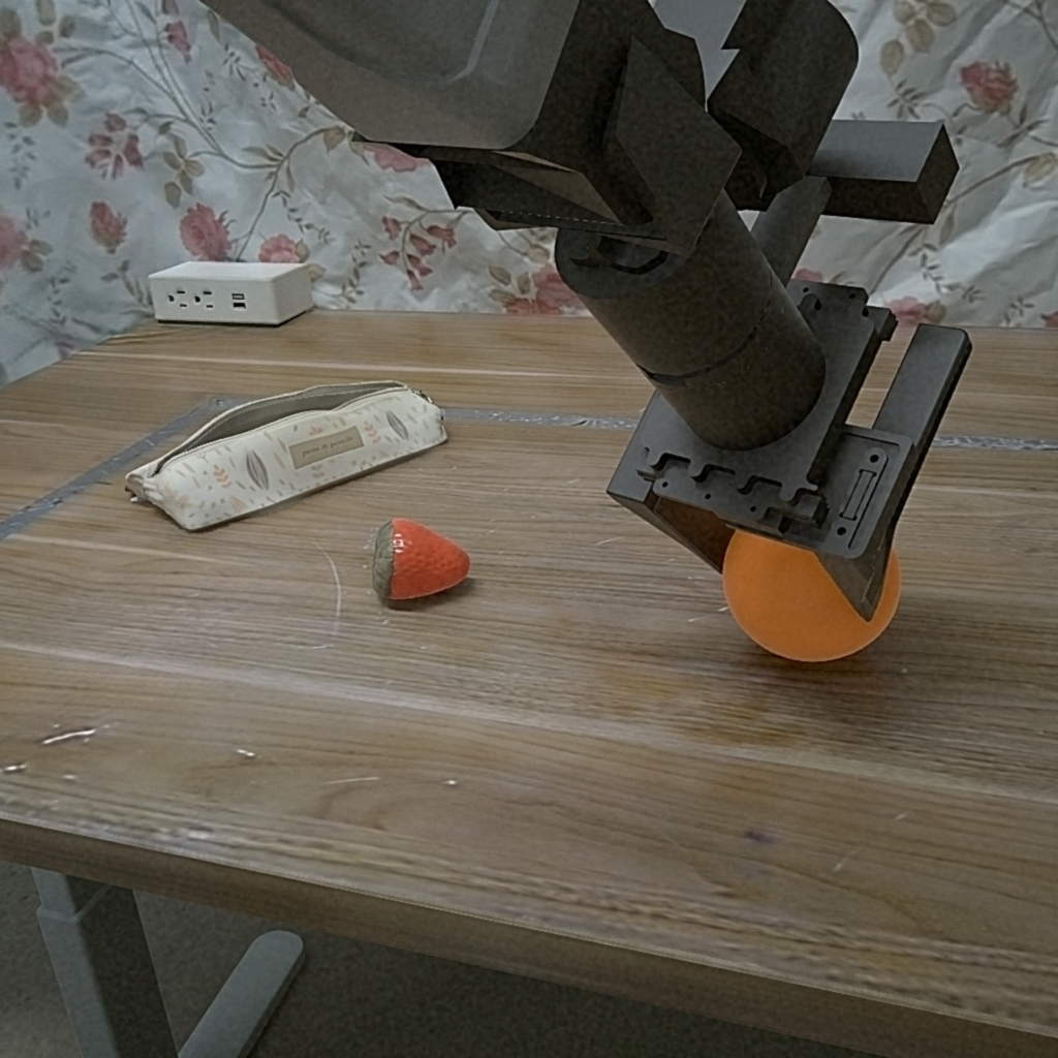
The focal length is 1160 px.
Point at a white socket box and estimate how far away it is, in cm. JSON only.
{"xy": [242, 288], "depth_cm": 109.2}
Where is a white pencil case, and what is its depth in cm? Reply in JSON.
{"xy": [220, 456], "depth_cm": 70.0}
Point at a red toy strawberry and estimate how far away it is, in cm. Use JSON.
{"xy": [395, 565], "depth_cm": 57.4}
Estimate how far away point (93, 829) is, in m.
0.45
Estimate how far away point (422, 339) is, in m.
1.03
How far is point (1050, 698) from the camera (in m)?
0.48
